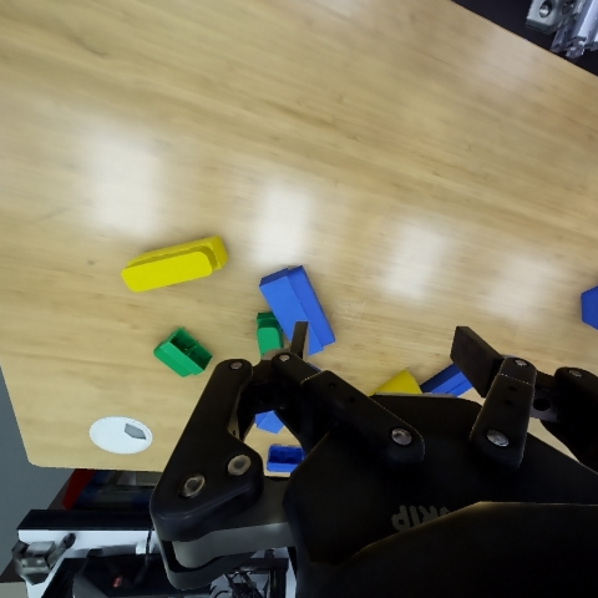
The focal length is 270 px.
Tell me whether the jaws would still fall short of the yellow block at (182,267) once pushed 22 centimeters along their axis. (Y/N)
N
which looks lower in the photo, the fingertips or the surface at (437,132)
the fingertips
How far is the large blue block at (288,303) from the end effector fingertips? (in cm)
approximately 19.5 centimeters
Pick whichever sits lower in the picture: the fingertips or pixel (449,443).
pixel (449,443)
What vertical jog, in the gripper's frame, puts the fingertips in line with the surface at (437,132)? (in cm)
up 15.4 centimeters
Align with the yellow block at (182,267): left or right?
left
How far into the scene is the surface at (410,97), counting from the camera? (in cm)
approximately 28.8 centimeters
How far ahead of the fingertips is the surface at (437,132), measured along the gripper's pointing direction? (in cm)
approximately 19.9 centimeters
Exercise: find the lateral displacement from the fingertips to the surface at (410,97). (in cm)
right 5.7 centimeters
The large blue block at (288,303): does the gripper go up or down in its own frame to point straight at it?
down
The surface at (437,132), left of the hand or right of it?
right
